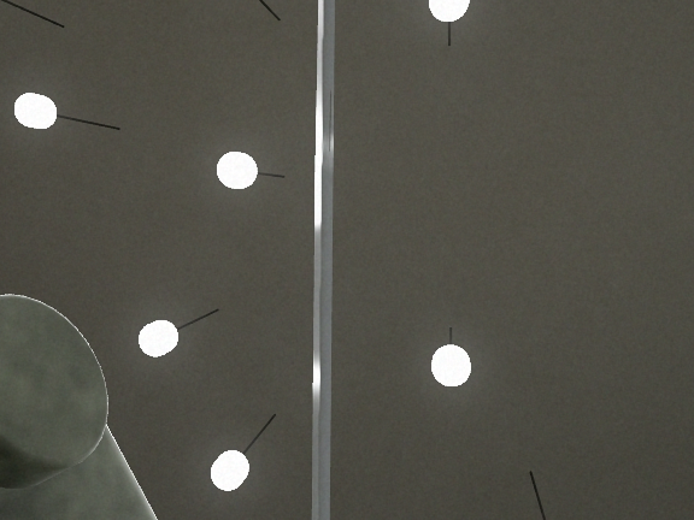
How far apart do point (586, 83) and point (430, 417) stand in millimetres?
1088

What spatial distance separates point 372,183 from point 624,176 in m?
0.713

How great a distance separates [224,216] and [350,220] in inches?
16.44

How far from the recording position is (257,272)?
6.509ft

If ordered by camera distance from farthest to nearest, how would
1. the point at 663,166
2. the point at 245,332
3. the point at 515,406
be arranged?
the point at 245,332, the point at 515,406, the point at 663,166

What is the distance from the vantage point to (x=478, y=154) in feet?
6.017

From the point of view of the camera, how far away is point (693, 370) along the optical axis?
5.897 ft

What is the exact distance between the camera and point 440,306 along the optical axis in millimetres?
1897

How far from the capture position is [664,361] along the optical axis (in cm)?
180.8

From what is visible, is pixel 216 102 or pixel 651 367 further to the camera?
pixel 216 102

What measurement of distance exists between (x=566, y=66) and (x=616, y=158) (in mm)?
295

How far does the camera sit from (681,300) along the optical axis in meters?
1.784

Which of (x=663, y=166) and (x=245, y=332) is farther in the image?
(x=245, y=332)

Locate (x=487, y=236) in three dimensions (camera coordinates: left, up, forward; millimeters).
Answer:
(-418, 70, 1853)

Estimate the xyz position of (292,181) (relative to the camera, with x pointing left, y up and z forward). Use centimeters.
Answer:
(17.5, 25.2, 193.5)

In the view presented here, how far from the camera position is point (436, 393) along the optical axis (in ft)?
6.316

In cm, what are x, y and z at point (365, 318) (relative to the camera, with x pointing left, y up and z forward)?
(-5.8, -18.5, 193.9)

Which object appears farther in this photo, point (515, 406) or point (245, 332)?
point (245, 332)

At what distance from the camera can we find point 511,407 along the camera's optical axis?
189.2 centimetres

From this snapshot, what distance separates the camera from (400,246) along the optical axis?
189.9cm

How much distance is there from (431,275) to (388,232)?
186 mm

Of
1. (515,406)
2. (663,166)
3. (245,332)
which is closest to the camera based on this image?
(663,166)

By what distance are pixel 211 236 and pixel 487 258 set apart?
2.901ft
